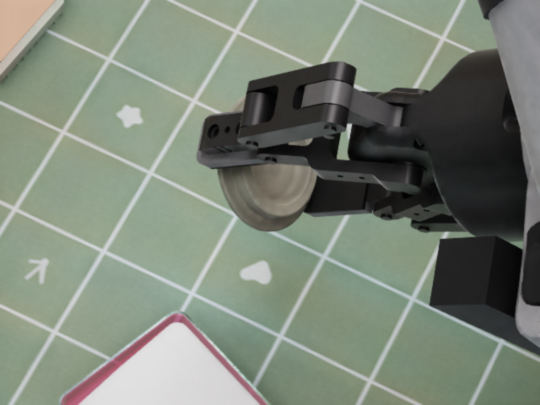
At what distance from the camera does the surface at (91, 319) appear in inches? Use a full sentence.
The depth at the surface at (91, 319) is 40.0 inches.

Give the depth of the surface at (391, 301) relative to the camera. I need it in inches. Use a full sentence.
In this image, the depth of the surface at (391, 301) is roughly 40.8 inches.

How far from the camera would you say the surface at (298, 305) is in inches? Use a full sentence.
The surface at (298, 305) sits 40.5 inches from the camera.

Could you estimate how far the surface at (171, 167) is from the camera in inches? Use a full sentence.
The surface at (171, 167) lies at roughly 41.7 inches from the camera.

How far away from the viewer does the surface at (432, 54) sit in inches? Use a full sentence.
The camera sees the surface at (432, 54) at a depth of 43.6 inches.

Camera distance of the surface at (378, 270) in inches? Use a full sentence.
Measured from the camera, the surface at (378, 270) is 41.1 inches away.

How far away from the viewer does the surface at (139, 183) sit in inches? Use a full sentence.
The distance between the camera and the surface at (139, 183) comes out to 41.5 inches.

